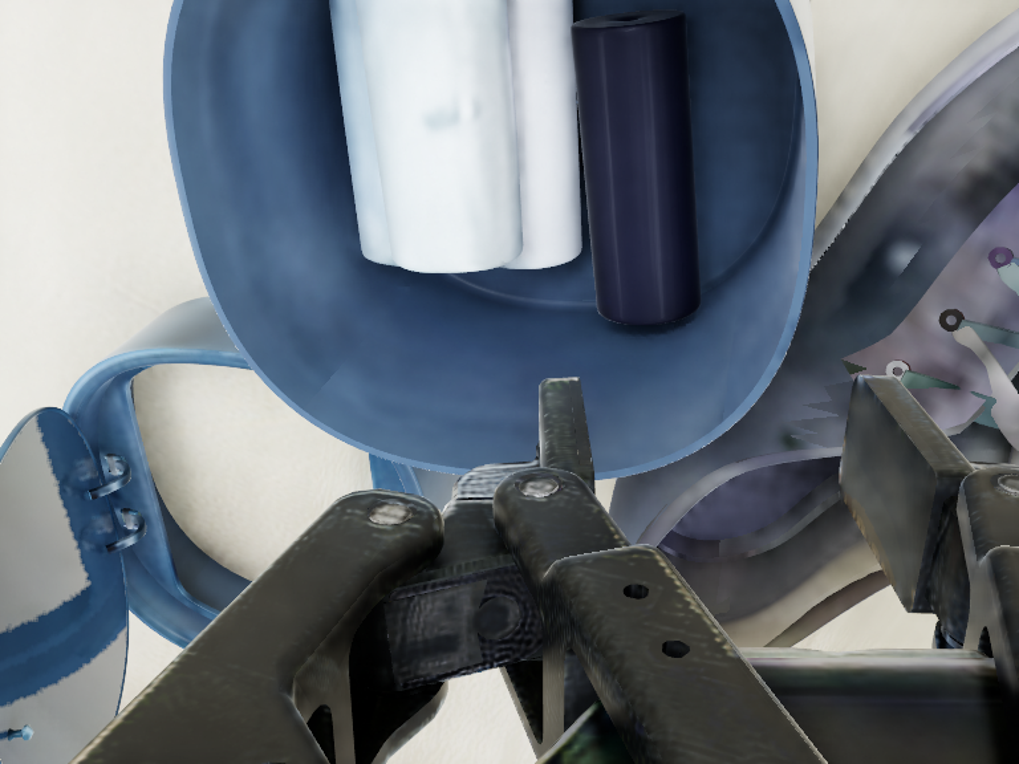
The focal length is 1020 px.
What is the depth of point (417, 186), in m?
0.246
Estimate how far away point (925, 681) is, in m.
0.094
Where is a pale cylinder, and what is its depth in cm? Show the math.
Location: (419, 105)
Edge pixels: (374, 139), (516, 127)
Size in the image = √((516 - 374)² + (139 - 127)²) = 143 px
Actual size ≈ 3.5 cm
Distance from the camera = focal length × actual size / size in the image = 1020 × 3.5 / 143 = 25.0 cm
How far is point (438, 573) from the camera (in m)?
0.119
